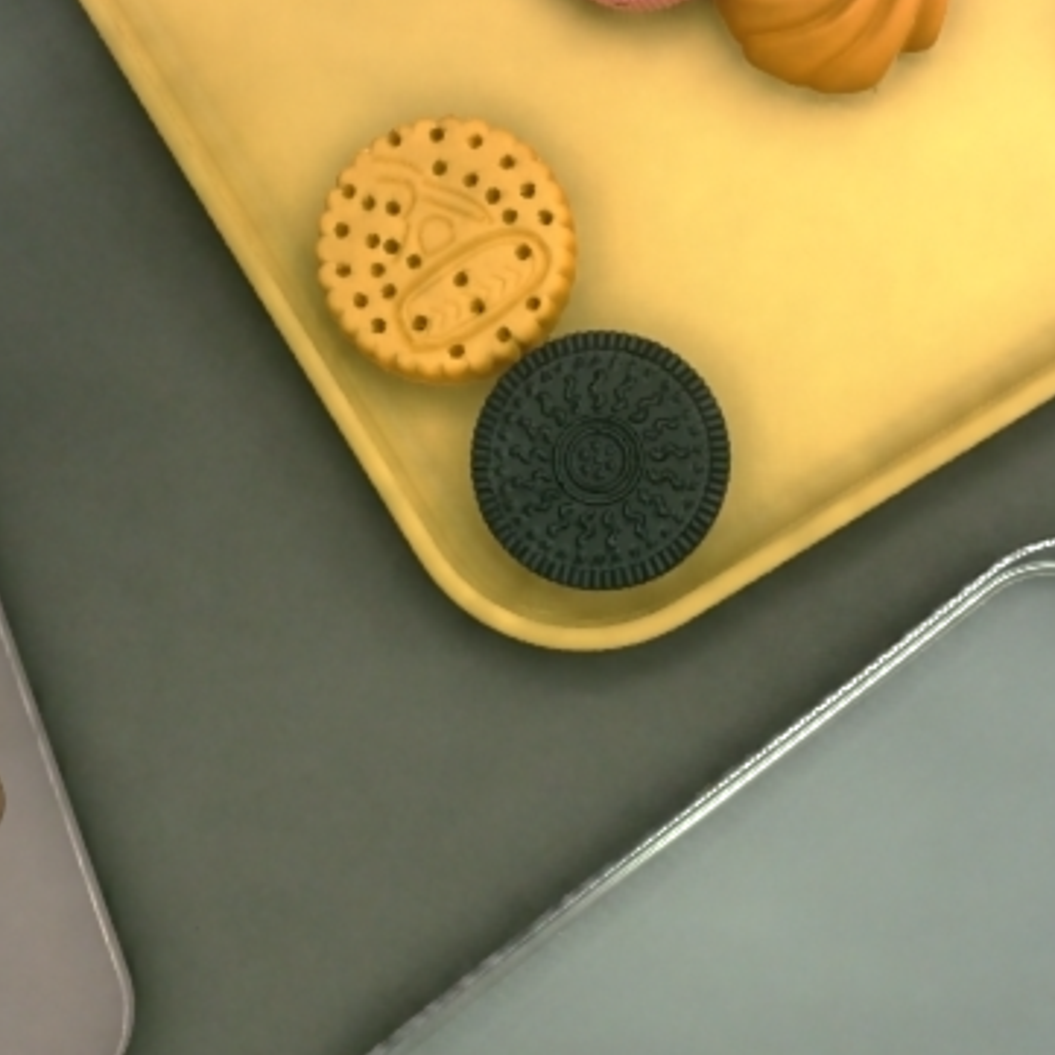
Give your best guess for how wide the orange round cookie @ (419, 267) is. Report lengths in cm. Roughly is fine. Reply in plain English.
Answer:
I'd estimate 5 cm.
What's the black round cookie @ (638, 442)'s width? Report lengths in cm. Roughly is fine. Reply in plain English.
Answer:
Just about 5 cm.
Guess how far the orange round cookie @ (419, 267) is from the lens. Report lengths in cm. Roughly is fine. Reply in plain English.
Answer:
Depth: 19 cm.
